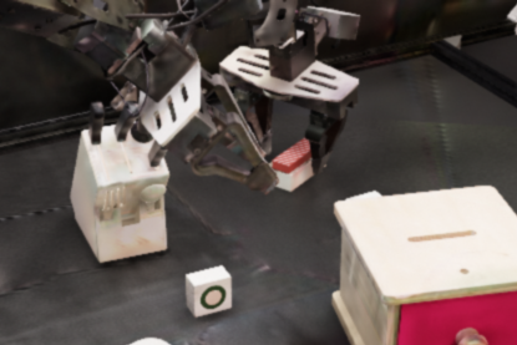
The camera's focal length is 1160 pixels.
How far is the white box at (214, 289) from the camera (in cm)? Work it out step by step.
Real size: about 4.2 cm
Edges: (186, 296), (230, 286)
Size in pixels = sqrt((230 - 186)^2 + (296 - 286)^2) = 45 px
Depth = focal length * real size / size in pixels = 1160 * 4.2 / 45 = 108.3 cm
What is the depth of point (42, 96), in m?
1.371
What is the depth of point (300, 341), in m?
1.036
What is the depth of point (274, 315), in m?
1.070
